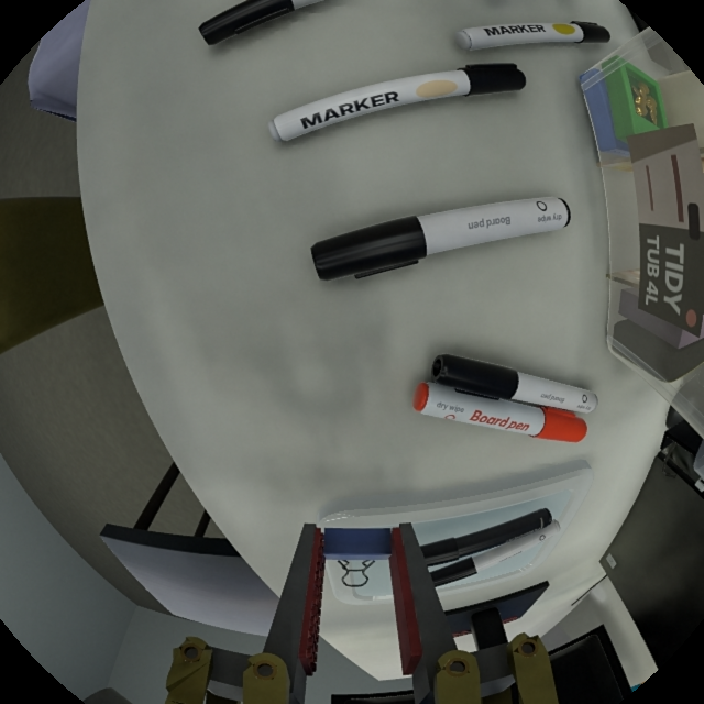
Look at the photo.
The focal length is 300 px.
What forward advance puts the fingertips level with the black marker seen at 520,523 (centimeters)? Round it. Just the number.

7

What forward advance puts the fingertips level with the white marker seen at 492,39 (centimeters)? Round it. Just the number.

3

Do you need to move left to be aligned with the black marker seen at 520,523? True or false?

false

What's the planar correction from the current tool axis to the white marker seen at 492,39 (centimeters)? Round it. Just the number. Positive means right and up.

+7, +24

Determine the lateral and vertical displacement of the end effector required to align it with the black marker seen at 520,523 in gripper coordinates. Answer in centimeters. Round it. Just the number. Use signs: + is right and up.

+13, -7

